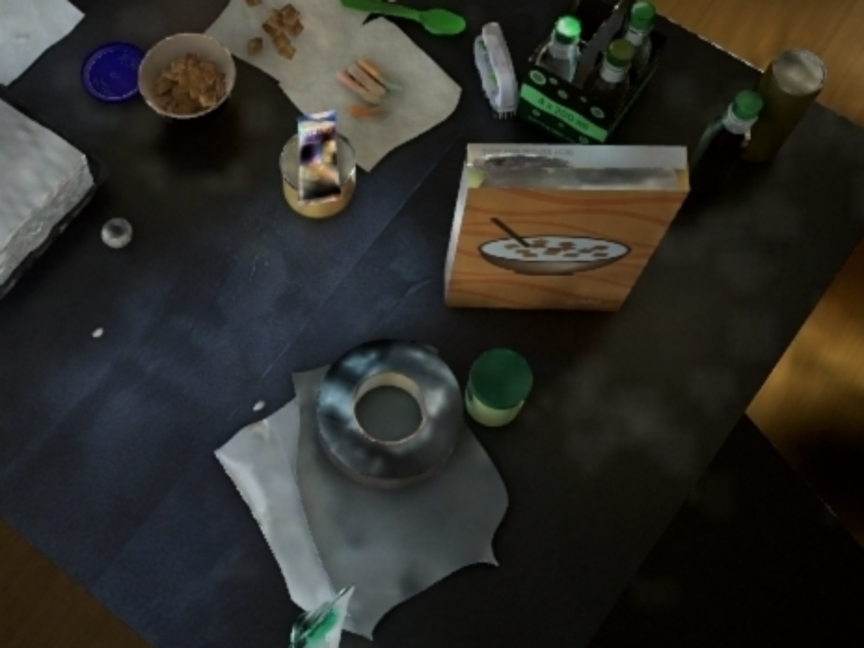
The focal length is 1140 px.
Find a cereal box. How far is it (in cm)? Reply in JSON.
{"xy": [524, 218], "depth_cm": 105.6}
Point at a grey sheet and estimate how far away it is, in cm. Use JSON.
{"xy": [349, 526], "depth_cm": 119.1}
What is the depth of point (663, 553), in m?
1.436
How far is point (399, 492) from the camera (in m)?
1.201
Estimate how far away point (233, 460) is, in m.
1.220
